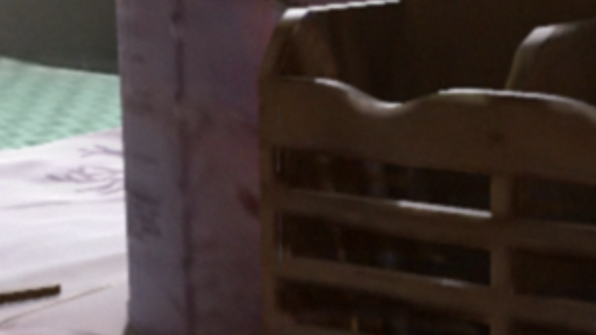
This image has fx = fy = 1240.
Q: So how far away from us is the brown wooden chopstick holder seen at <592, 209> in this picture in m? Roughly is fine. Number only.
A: 0.32
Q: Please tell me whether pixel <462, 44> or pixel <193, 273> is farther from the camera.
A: pixel <193, 273>
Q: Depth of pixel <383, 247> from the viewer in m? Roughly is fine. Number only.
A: 0.37
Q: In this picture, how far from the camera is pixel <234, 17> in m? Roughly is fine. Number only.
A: 0.45
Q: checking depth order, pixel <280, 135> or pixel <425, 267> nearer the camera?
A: pixel <280, 135>
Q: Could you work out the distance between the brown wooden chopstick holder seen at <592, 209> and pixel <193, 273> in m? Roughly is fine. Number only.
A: 0.19
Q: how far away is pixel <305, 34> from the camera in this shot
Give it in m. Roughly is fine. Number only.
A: 0.32
